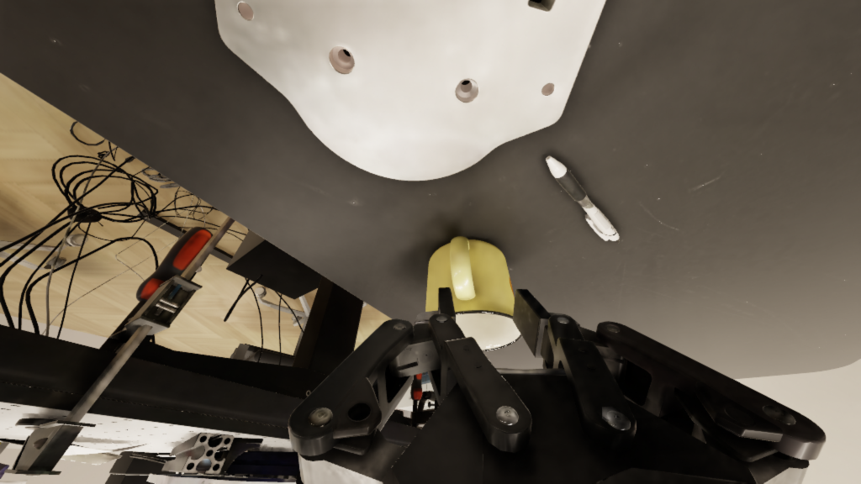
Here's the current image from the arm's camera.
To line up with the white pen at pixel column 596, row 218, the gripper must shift right.
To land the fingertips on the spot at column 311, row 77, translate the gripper ten centimetres left, thirteen centimetres up and two centimetres forward.
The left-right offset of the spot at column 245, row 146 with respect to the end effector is seventeen centimetres left.
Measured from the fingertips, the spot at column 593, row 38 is sixteen centimetres away.
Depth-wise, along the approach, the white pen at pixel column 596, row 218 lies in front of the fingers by nine centimetres.
